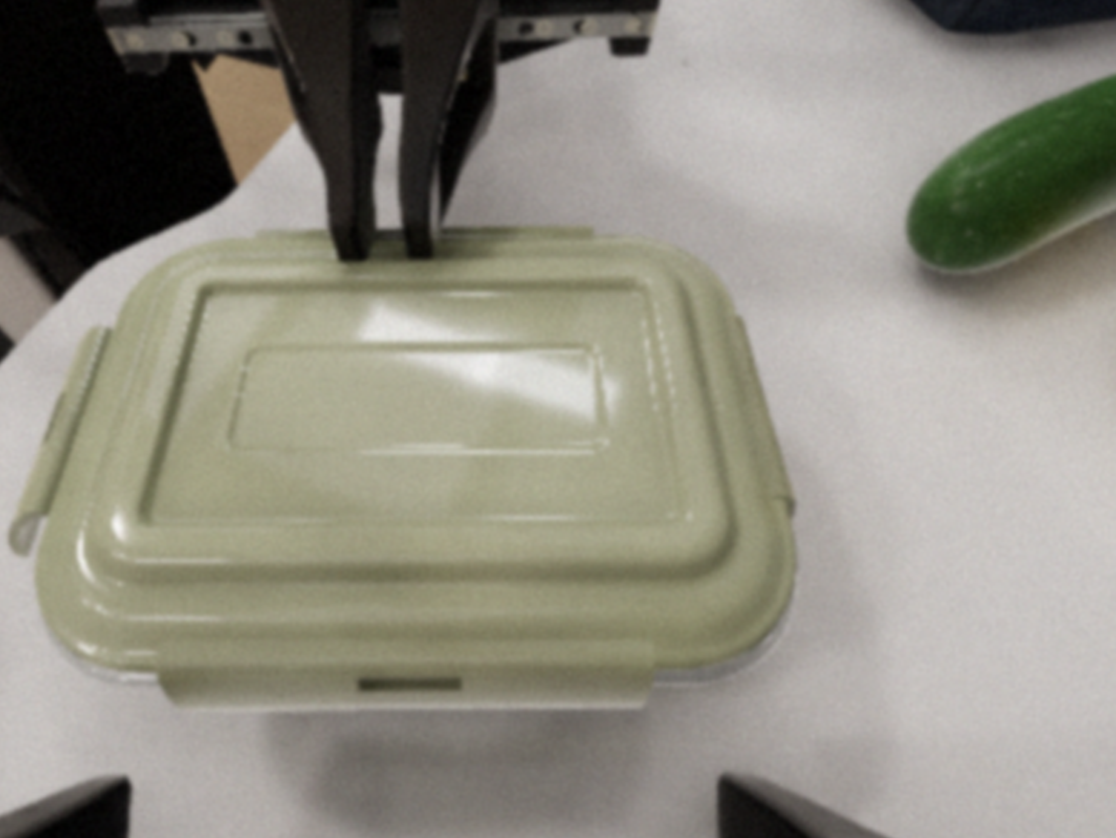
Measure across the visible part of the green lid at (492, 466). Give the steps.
Physical span ≈ 14.8 cm
Edge pixels: (28, 471), (785, 464)
Apparent span = √((785 − 28)² + (471 − 464)²) = 757 px
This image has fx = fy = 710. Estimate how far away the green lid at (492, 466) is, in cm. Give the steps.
Depth = focal length × physical span / apparent span = 710 × 14.8 / 757 = 13.9 cm
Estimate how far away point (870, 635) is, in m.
0.173
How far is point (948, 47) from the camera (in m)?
0.307
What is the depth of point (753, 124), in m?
0.280
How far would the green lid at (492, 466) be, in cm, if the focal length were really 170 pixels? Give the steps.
Depth = focal length × physical span / apparent span = 170 × 14.8 / 757 = 3.3 cm
